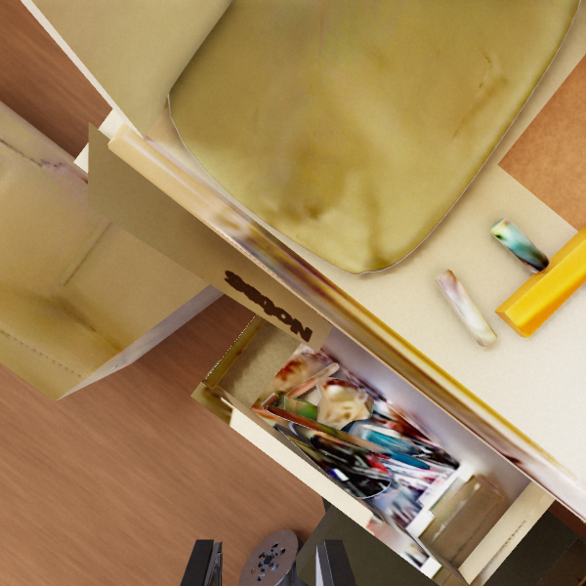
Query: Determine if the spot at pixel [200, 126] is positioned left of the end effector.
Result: Yes
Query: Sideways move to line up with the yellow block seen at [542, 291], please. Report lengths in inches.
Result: The side-to-side move that centers the gripper on the yellow block seen at [542, 291] is 5.7 in right.
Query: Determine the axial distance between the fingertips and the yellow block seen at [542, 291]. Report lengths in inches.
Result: Measured along the approach axis, the fingertips are short of the yellow block seen at [542, 291] by 2.7 in.
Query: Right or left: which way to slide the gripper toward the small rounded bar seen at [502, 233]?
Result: In this image, the small rounded bar seen at [502, 233] sits on the gripper's right.
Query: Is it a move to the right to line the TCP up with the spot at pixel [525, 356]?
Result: Yes
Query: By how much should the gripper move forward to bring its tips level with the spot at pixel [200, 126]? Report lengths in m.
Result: Along where the gripper points, the separation between its tips and the spot at pixel [200, 126] is 0.069 m.
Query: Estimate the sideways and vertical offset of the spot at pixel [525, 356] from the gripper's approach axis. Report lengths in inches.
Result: In the gripper's frame, pointing the fingers straight at the spot at pixel [525, 356] calls for a shift of 5.7 in right and 2.6 in up.
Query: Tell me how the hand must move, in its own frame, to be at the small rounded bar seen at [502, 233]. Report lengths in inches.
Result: In the end effector's own frame, reaching the small rounded bar seen at [502, 233] takes a move of 4.9 in right, 5.3 in up and 2.7 in forward.
